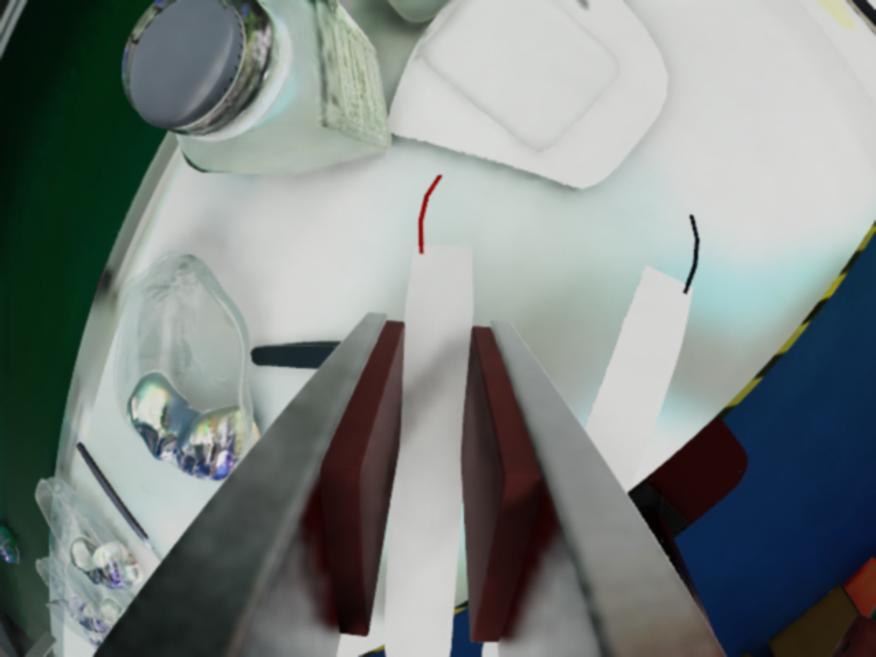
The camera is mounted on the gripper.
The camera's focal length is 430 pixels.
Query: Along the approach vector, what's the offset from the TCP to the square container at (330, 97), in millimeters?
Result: 60
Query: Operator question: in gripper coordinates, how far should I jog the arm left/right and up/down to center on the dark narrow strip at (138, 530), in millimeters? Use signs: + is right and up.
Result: -290, -246
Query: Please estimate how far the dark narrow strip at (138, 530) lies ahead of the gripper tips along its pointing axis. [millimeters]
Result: 173
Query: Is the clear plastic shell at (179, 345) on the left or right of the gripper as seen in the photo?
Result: left
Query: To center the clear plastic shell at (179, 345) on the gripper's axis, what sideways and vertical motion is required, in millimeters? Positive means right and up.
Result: -167, -50
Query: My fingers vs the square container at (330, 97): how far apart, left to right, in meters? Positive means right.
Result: -0.032
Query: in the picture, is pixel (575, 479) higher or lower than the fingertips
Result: lower
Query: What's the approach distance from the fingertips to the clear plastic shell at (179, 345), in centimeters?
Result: 16.0
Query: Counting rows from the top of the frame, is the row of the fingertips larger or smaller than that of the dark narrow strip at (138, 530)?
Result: smaller
